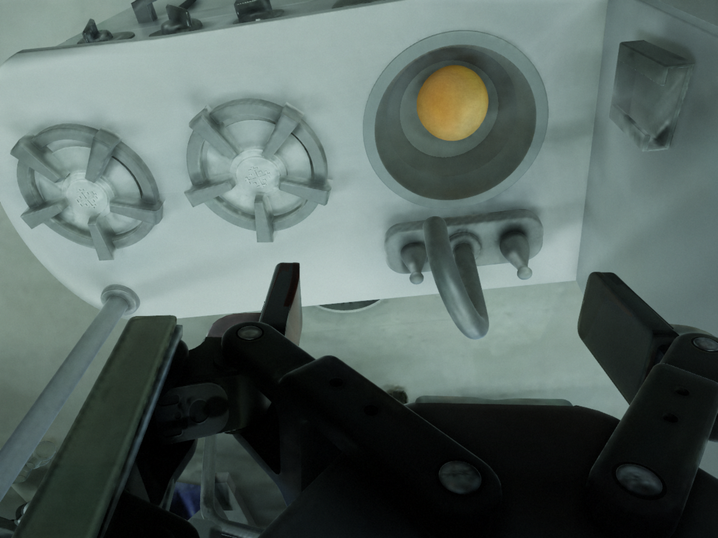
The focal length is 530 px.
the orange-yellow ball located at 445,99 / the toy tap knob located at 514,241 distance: 5.9 in
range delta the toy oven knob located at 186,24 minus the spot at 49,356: -33.7 in
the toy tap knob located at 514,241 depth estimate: 19.9 in
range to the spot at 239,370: 4.2 in
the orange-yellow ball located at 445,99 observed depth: 17.8 in
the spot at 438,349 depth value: 49.8 in
